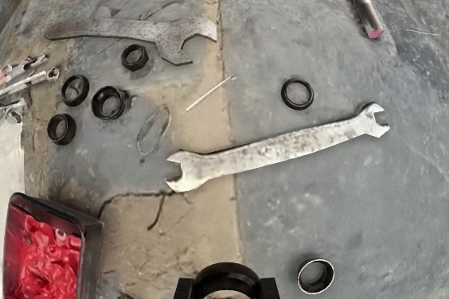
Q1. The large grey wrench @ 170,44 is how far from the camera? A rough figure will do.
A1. Around 28 cm.

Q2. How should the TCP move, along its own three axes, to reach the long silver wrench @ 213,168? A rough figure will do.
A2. Left: 1 cm, then up: 4 cm, then forward: 12 cm.

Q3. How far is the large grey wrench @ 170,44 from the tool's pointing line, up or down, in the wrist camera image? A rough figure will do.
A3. Up: 17 cm.

